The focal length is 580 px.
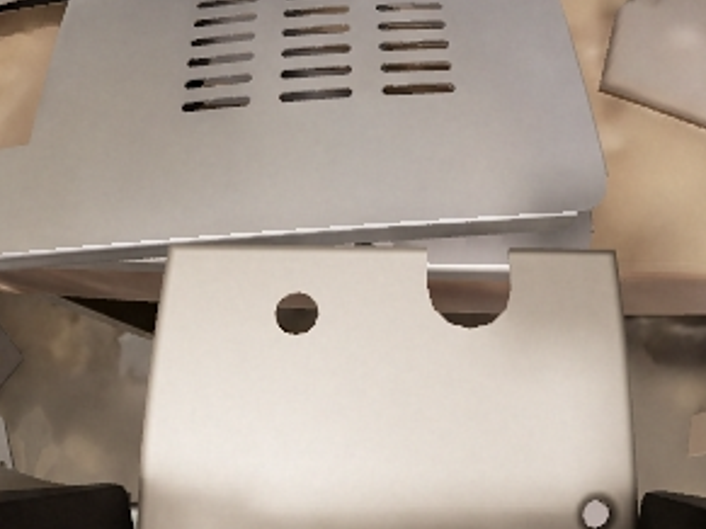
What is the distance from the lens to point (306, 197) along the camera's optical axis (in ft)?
0.473

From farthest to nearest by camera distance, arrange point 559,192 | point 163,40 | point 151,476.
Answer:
point 163,40 > point 559,192 > point 151,476

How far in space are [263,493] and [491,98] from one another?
0.390ft

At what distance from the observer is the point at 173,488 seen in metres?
0.078

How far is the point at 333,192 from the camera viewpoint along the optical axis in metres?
0.144

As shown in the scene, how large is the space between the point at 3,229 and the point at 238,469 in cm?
11.5

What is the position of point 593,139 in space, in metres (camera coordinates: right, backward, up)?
(0.065, -0.146, 0.034)

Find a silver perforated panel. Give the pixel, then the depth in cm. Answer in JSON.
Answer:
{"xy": [326, 180], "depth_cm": 14.5}

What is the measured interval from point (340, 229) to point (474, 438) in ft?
0.246

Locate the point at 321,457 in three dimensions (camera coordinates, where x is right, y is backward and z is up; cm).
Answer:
(-0.5, -7.8, -2.7)

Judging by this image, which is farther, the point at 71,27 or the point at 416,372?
the point at 71,27

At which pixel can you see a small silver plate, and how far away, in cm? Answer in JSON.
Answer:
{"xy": [420, 498], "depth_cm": 7.5}

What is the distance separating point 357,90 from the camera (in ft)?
0.504

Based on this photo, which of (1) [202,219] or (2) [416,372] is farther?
(1) [202,219]

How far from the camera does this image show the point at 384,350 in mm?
83

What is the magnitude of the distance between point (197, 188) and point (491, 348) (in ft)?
0.308

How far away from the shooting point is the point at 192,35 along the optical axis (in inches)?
6.41

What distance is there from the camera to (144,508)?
0.077 metres

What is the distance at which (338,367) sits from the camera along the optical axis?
8.3cm
